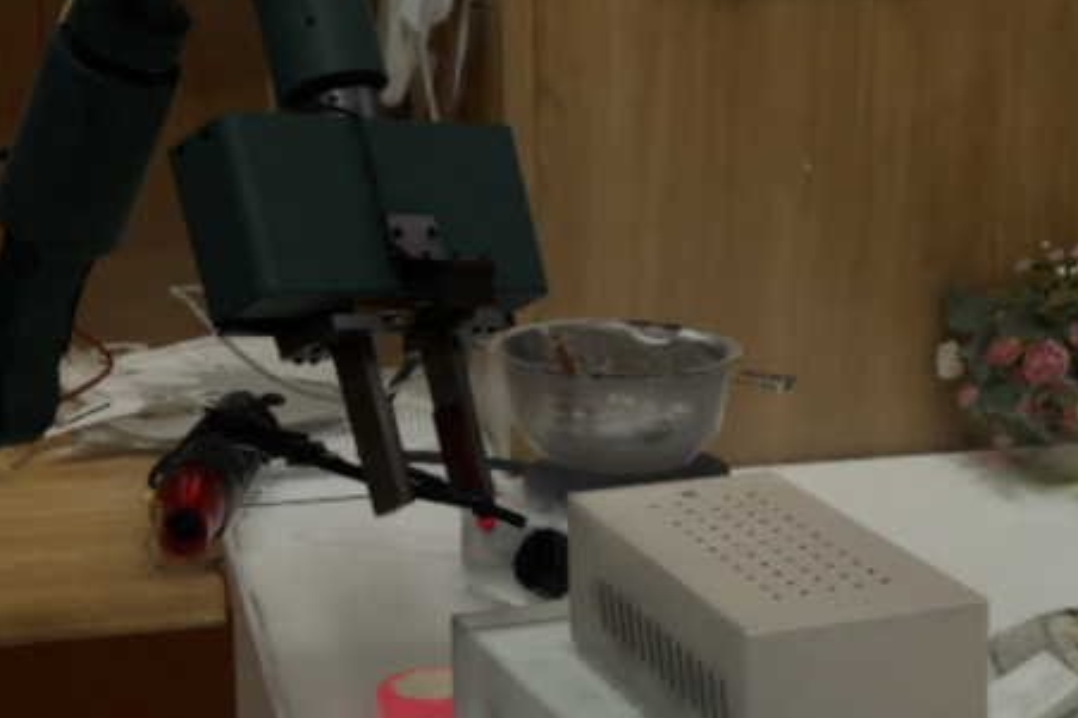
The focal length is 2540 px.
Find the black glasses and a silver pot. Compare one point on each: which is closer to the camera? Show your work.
Black glasses: at (268, 440), depth: about 101.4 cm
Silver pot: at (583, 425), depth: about 120.9 cm
Comparison: 101.4 < 120.9
Answer: black glasses
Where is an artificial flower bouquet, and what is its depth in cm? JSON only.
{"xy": [1045, 378], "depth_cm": 137.8}
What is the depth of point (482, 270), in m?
0.98
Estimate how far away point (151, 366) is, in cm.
158.0
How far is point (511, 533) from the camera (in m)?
1.23
